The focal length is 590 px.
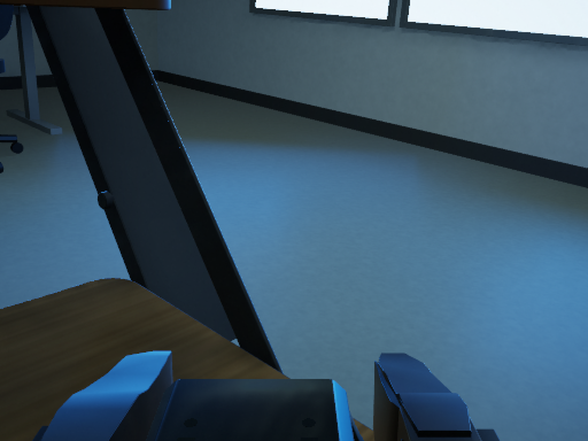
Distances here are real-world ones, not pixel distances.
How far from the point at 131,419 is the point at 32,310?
0.12 metres

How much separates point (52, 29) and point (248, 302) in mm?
156

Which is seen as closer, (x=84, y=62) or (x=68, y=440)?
(x=68, y=440)

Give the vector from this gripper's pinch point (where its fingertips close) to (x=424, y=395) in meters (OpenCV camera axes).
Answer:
(0.034, -0.005, -0.035)

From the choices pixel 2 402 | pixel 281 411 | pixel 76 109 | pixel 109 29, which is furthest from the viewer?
pixel 76 109

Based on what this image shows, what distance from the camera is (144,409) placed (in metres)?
0.13

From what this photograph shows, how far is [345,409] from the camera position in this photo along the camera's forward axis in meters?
0.09

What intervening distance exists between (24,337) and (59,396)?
1.55 inches

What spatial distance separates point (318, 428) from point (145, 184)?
0.20m

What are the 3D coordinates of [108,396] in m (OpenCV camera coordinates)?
(-0.040, 0.038, 0.126)

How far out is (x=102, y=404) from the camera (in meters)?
0.12

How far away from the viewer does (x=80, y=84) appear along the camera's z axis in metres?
0.26

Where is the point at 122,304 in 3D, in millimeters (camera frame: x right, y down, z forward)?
(-68, 34, 234)

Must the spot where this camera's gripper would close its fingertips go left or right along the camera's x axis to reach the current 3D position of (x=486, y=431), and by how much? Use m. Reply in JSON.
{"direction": "right", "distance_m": 0.047}

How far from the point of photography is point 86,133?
25.6cm

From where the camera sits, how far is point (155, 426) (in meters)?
0.08

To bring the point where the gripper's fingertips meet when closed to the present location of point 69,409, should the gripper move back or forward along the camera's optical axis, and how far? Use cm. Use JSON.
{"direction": "back", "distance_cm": 4.1}

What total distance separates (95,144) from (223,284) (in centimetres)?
9.4

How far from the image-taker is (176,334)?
8.51 inches

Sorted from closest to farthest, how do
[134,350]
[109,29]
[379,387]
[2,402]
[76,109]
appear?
[379,387]
[2,402]
[134,350]
[109,29]
[76,109]

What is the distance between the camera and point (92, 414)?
0.389ft

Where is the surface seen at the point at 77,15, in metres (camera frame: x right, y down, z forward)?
(-0.100, -0.095, 0.272)

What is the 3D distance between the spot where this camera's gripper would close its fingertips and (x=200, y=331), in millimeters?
65

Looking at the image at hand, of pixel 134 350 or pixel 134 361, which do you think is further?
pixel 134 350

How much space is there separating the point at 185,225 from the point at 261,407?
0.20 metres

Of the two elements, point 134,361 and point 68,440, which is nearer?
point 68,440

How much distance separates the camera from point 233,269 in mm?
206
